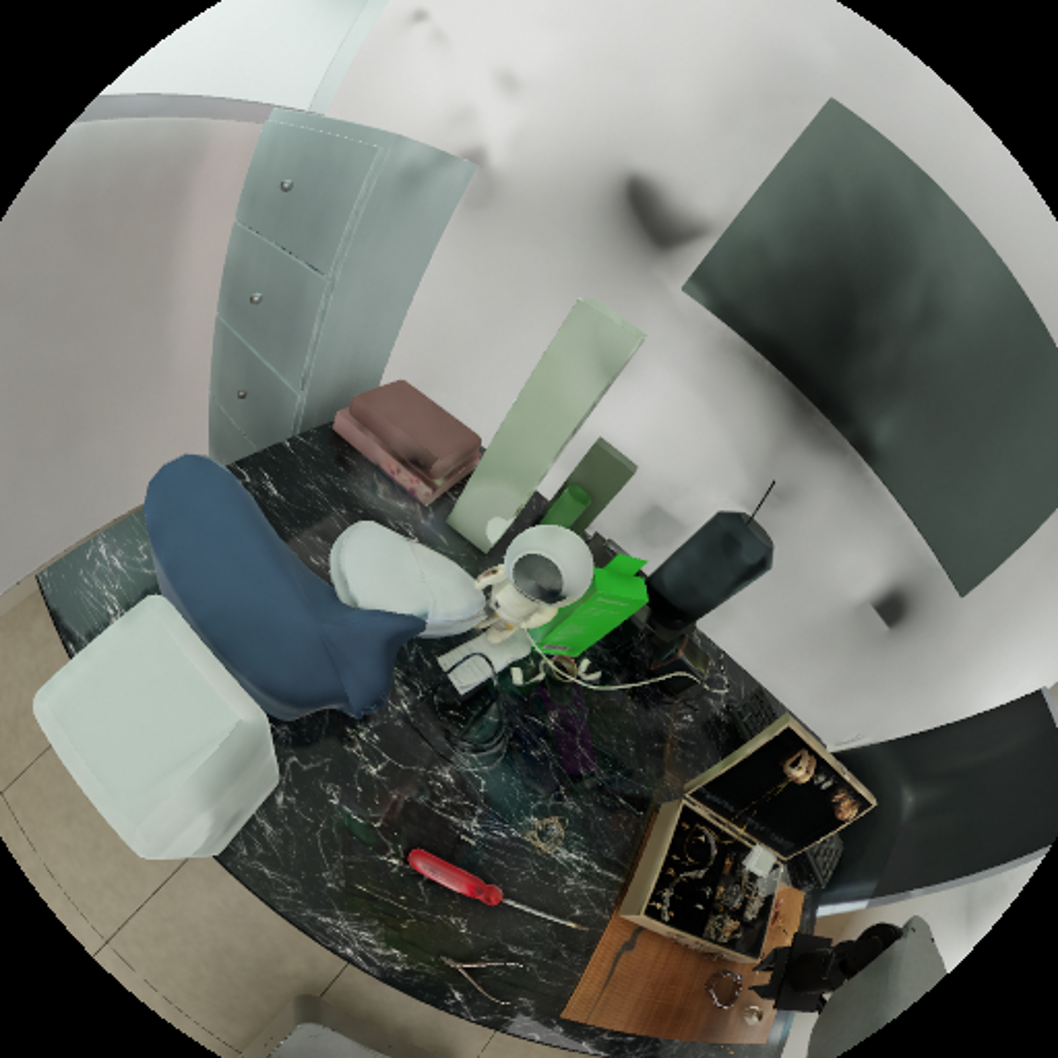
### closer one? the white storage container / the dark grey cylinder
[A] the dark grey cylinder
[B] the white storage container
[B]

### For a two-finger grasp, how wide is the tall pale green box near (581, 350)?
[A] 20 millimeters
[B] 41 millimeters
[C] 83 millimeters
[C]

### I want to know how far the jewelry box lid is from the camera.
[A] 206 millimeters
[B] 921 millimeters
[C] 1945 millimeters
[D] 436 millimeters
[D]

